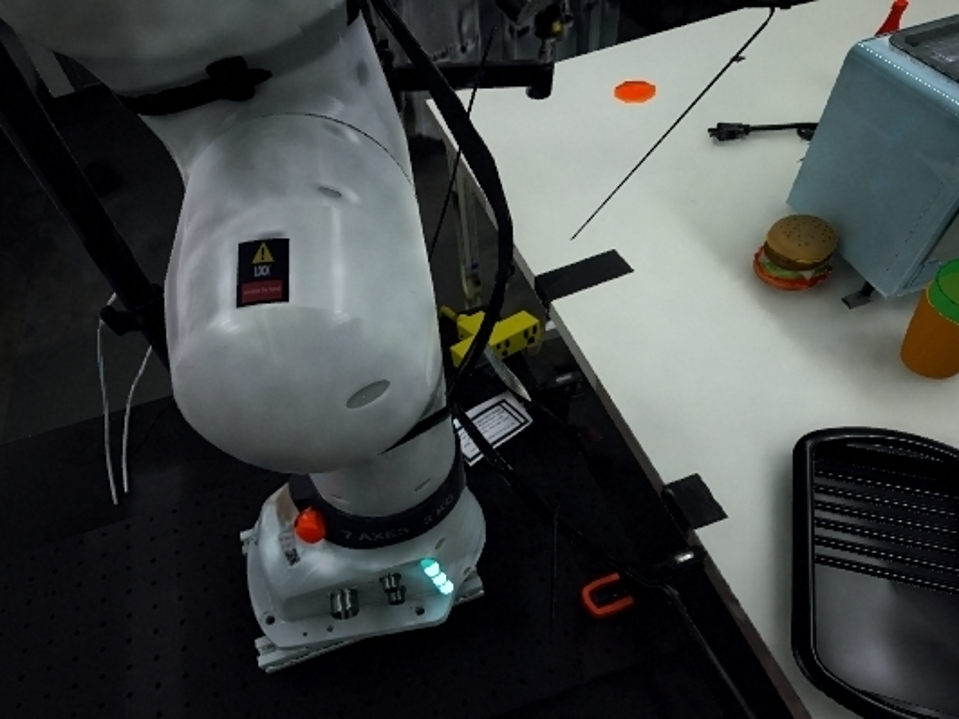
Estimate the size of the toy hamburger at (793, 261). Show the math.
Real span: about 8.1 cm
Endpoints: (788, 290), (802, 215)
Span in pixels = sqrt((802 - 788)^2 + (290 - 215)^2) = 76 px
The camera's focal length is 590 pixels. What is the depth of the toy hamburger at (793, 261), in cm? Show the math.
Depth = focal length * real span / span in pixels = 590 * 8.1 / 76 = 62.9 cm
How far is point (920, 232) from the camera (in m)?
0.550
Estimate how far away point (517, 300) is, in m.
1.809
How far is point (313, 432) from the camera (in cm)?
20.4
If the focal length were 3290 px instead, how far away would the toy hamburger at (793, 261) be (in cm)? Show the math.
Depth = focal length * real span / span in pixels = 3290 * 8.1 / 76 = 350.6 cm
